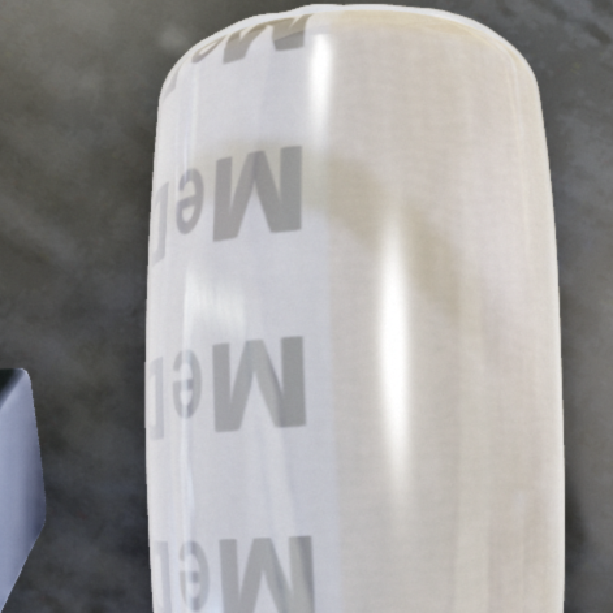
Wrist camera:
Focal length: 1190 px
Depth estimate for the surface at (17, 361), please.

17.8 centimetres

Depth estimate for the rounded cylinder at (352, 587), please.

12.2 centimetres

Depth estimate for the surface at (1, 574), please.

13.1 centimetres

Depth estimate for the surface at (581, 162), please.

17.9 centimetres

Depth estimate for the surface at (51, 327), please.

17.9 centimetres

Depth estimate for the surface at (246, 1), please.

18.6 centimetres

